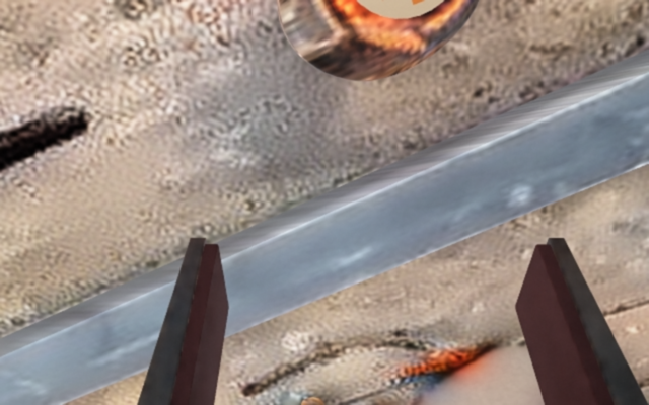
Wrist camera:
For the grey metal bar at [433, 215], what's the left/right correction for the gripper? Use a full sentence. -> To be in line with the grey metal bar at [433, 215], the fingertips should slide 1.3 in to the right.
If the hand keeps moving straight where it points, how far until the fingertips are level with the grey metal bar at [433, 215]? Use a full sentence. -> The approach-axis offset between the TCP and the grey metal bar at [433, 215] is 3.1 in.
Where's the spot at [519, 130] relative to the claw, left or right? Use a full sentence. -> In the photo, the spot at [519, 130] is found to the right of the gripper.
